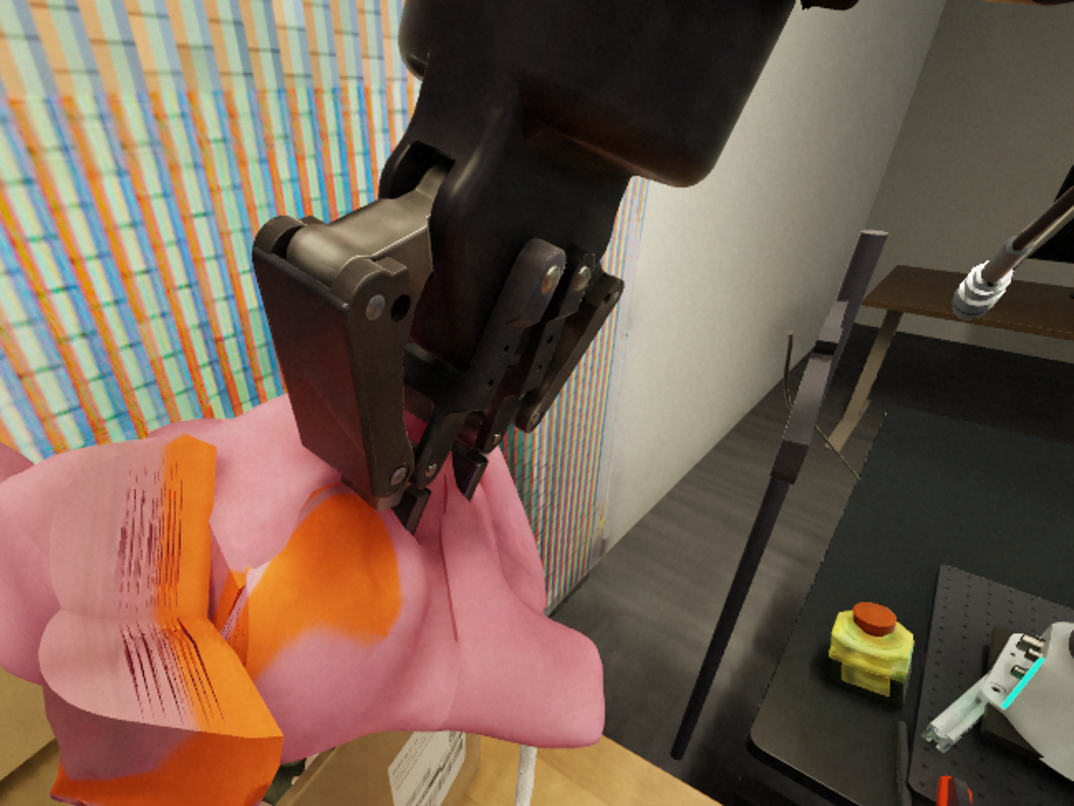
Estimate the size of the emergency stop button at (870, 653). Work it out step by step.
Physical span ≈ 12.0 cm
Endpoints: (860, 696), (883, 605)
Span in pixels = √((883 - 860)² + (696 - 605)²) = 94 px
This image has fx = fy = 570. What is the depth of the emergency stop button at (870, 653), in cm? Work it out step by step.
Depth = focal length × physical span / span in pixels = 570 × 12.0 / 94 = 72.8 cm
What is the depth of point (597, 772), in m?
0.599
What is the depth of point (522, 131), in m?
0.104
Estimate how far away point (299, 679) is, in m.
0.133
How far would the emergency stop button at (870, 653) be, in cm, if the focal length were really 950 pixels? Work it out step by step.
Depth = focal length × physical span / span in pixels = 950 × 12.0 / 94 = 121.3 cm
